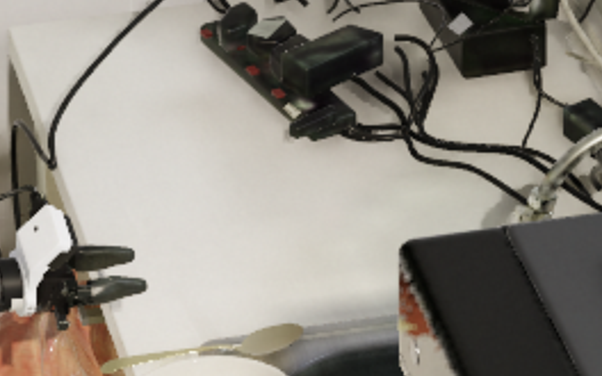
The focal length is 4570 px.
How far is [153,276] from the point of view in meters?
4.495

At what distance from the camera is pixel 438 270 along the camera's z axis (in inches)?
142.74

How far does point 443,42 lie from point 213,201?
390 mm

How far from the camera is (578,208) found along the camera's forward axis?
4592mm

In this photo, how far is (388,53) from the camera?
487.5 centimetres

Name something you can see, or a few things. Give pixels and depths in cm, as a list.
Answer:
- black power strip (242, 48): 483.8 cm

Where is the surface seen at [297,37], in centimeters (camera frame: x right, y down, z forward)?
(-0.4, -15.8, 480.1)

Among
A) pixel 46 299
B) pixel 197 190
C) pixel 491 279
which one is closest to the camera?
pixel 491 279

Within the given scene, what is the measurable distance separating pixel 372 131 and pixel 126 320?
43.0 centimetres

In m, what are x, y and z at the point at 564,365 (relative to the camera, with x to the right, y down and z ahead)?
(0.202, 0.136, 3.502)

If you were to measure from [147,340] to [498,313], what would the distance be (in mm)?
881

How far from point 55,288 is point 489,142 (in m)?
0.629

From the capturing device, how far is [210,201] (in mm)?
4617

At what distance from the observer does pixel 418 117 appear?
4.732 m

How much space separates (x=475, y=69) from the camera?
15.796 feet

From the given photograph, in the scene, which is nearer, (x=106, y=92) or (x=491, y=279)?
(x=491, y=279)

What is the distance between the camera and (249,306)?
4.445m

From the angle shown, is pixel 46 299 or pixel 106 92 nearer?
pixel 46 299
